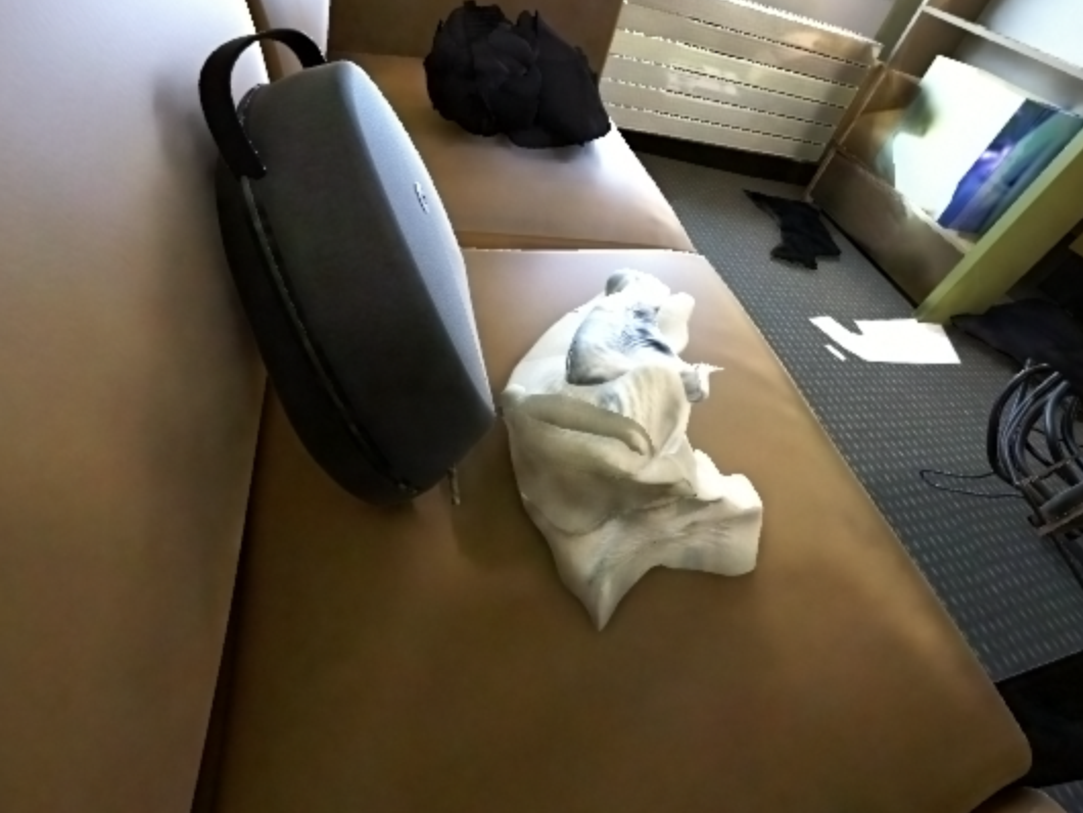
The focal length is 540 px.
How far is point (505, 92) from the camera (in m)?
0.713
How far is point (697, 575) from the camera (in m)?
0.370
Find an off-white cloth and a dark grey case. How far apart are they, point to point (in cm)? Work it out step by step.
Off-white cloth: pixel (673, 501), depth ~ 33.1 cm
Dark grey case: pixel (370, 225), depth ~ 26.0 cm
Difference across the image ~ 22.3 cm
Depth difference = 33.1 - 26.0 = 7.1 cm
Distance = sqrt(difference across the image**2 + depth difference**2) = sqrt(22.3**2 + 7.1**2) = 23.4 cm
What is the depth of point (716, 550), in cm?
37.4
